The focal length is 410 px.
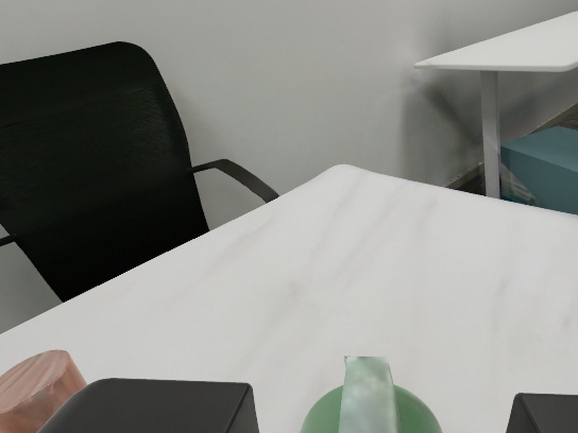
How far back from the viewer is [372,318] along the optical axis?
369 mm

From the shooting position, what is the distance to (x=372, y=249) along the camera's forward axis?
464 millimetres

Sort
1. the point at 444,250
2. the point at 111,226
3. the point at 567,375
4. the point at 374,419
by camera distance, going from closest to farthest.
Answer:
the point at 374,419 → the point at 567,375 → the point at 444,250 → the point at 111,226

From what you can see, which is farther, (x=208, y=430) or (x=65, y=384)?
(x=65, y=384)

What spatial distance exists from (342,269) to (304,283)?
4.4cm

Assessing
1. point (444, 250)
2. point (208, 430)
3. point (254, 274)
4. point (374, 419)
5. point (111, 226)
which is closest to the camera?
point (208, 430)

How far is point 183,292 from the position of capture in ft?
1.637

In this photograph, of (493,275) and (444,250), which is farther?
(444,250)

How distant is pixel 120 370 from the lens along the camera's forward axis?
412 millimetres

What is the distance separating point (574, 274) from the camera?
1.106ft

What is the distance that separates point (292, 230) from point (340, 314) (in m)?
0.191

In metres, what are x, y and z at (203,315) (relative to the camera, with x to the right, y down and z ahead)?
(-0.081, 0.099, 0.448)

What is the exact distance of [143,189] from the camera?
42.59 inches

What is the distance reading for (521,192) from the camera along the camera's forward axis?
1.642 meters

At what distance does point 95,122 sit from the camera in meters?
1.059

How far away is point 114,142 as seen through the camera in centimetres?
107.3

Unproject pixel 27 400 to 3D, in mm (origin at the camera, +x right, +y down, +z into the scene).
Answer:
(-133, 96, 253)

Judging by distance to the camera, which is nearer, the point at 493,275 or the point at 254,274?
the point at 493,275

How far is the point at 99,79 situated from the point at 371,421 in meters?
1.115

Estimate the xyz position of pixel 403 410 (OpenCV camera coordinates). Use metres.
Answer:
(0.058, 0.094, 0.201)

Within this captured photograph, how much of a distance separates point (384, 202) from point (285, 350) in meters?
0.270

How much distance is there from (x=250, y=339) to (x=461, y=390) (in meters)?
0.191

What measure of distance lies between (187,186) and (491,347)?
0.935 metres
